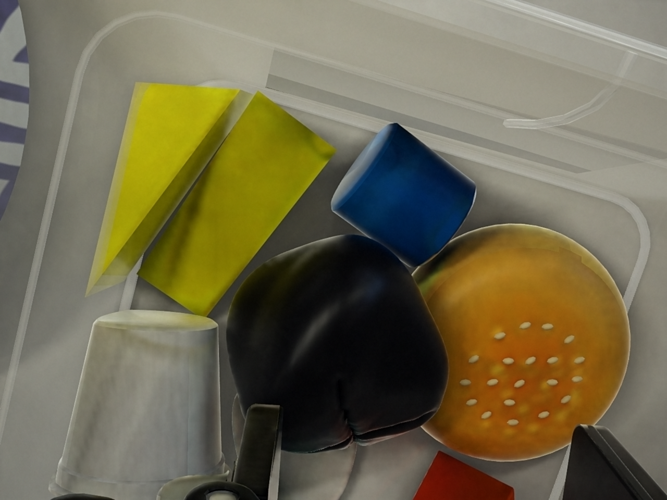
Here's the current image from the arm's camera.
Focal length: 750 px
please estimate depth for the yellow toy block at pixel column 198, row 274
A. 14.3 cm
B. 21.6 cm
B. 21.6 cm
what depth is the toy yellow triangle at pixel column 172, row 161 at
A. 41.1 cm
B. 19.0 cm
B. 19.0 cm
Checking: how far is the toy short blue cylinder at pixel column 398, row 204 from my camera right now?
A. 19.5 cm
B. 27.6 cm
A. 19.5 cm
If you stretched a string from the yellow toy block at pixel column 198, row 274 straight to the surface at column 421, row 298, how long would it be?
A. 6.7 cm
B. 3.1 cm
A. 6.7 cm
